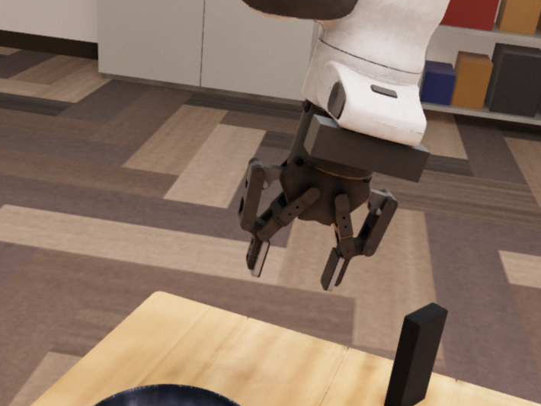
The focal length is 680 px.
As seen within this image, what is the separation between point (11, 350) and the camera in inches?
65.23

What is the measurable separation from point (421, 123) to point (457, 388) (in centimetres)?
49.5

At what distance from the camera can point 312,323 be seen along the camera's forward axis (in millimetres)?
1902

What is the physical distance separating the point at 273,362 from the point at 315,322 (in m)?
1.039

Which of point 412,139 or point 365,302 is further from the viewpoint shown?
point 365,302

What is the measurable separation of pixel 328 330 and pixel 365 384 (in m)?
1.025

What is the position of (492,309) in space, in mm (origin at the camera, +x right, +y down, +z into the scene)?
(684, 329, 2071)

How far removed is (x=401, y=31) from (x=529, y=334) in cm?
167.0

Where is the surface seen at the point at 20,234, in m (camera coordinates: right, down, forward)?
(-0.809, 0.103, 2.214)

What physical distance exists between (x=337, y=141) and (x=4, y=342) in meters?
1.434

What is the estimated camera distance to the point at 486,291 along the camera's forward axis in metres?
2.173

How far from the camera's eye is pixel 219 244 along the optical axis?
2.289 metres

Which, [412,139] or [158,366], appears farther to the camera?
[158,366]

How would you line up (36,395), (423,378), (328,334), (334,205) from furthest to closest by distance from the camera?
(328,334)
(36,395)
(423,378)
(334,205)

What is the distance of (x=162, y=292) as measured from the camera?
40.00 inches

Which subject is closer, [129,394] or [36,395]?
[129,394]

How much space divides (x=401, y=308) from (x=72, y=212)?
1185mm

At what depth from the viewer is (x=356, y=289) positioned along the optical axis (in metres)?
2.100

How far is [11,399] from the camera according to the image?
58.95 inches

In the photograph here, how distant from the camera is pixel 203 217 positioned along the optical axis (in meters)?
2.467

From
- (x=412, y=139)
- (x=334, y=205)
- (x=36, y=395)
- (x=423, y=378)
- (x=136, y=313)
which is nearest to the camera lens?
(x=412, y=139)

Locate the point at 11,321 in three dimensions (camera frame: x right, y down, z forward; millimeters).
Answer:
(-678, 312, 1768)

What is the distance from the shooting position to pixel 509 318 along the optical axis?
6.677 ft
